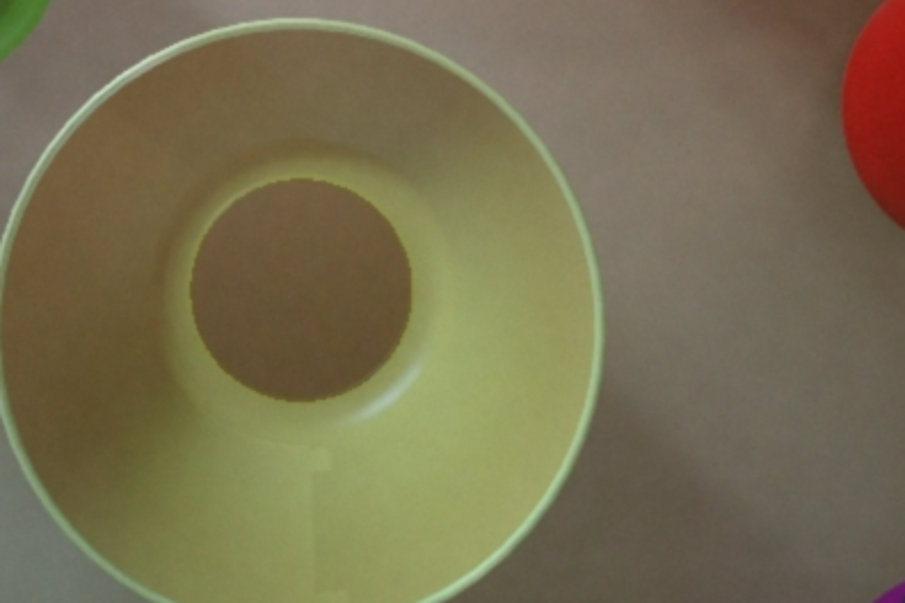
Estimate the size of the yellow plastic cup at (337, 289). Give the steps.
Physical size ≈ 8.0 cm
Opposite edges: (79, 548), (516, 111)
Apparent size = √((516 - 79)² + (548 - 111)²) = 618 px
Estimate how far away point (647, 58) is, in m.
0.253
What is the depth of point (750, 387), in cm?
24.9
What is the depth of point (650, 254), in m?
0.251
